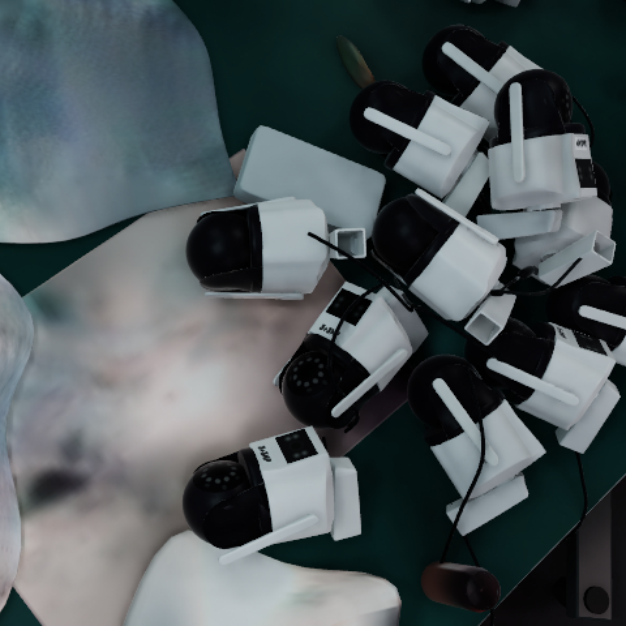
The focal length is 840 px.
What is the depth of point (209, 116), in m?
1.122
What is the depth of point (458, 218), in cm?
105.7
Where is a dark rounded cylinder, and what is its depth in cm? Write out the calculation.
Pixel: (470, 594)
Edge pixels: (456, 607), (465, 564)
Apparent size = √((465 − 456)² + (607 − 564)²) = 44 px
True size ≈ 5.2 cm
Depth = focal length × true size / apparent size = 840 × 5.2 / 44 = 99.3 cm
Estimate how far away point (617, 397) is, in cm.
108.0
